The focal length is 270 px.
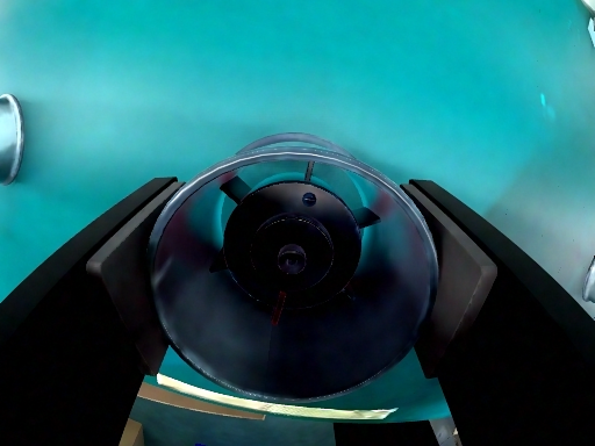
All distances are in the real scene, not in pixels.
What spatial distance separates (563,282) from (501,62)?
6.45 inches

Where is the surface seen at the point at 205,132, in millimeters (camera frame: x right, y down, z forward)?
(-38, -37, 103)

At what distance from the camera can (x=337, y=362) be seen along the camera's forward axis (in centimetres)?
5.8

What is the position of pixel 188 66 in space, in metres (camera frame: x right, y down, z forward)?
(-0.045, -0.065, 0.095)

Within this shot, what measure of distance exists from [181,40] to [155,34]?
0.015 metres

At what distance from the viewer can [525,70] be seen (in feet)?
0.305

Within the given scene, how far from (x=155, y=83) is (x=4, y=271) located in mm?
198

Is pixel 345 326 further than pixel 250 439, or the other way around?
pixel 250 439

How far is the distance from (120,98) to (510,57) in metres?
0.193

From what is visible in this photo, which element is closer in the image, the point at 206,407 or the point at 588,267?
the point at 588,267

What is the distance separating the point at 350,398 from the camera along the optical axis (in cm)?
15.0

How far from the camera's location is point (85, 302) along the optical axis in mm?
29

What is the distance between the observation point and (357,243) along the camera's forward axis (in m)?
0.068

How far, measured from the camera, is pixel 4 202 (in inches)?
4.22

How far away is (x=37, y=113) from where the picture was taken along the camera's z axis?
0.094 meters

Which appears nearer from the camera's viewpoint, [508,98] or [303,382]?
[303,382]

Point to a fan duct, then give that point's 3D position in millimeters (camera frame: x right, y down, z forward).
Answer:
[363, 306], at (18, 22, 70)

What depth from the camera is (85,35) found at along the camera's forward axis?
8.5cm
